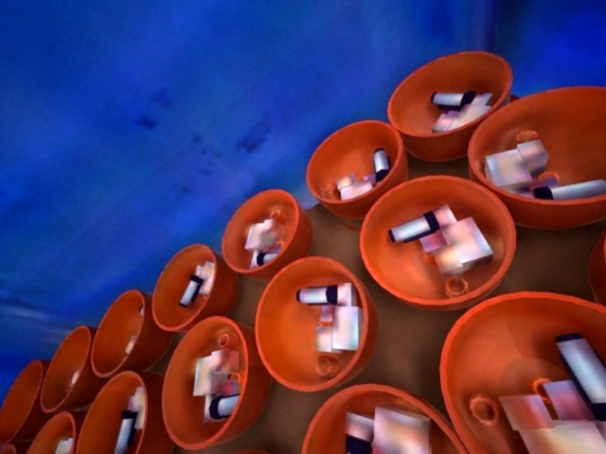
the round orange container located at 359,163 or pixel 539,378 nearer to camera
Pixel 539,378

how much further is pixel 435,347 than pixel 596,393 from the cam
(Unit: cm) No need to be exact. Spell it out.
Four centimetres

So is pixel 461,137 further from the camera than 20 centimetres, would you say?
No

Is pixel 589,144 at a shallower depth than pixel 578,450?
No

Please tell me the depth of pixel 573,365 as seen from the camera. (Unit: cm) No need to be exact. Spell it out.
Eight centimetres

